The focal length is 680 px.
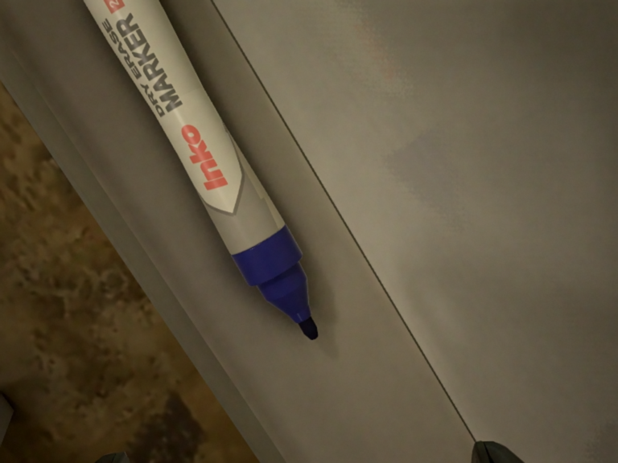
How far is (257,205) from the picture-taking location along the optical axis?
17.8cm

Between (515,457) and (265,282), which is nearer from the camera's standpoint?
(515,457)

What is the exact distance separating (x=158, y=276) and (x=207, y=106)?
0.048 m

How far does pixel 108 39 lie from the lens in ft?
0.566

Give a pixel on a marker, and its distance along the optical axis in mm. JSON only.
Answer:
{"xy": [135, 35], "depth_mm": 168}

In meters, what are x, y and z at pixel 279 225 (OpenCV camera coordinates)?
(-0.008, -0.002, 0.182)

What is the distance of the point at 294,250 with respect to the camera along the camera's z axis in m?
0.183

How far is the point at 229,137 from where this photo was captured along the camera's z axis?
0.588 feet

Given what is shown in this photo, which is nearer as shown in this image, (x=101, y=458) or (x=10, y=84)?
(x=101, y=458)

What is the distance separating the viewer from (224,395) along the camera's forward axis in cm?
18.5

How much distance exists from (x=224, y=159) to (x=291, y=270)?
0.035 meters

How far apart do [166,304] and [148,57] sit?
64 millimetres

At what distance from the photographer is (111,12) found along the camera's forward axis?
0.167m

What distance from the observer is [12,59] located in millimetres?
173

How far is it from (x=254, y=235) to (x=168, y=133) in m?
0.035

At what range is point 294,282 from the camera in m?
0.183

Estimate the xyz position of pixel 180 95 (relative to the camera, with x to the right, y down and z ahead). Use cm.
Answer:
(-3.2, -3.5, 17.2)

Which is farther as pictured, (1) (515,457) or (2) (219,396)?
(2) (219,396)
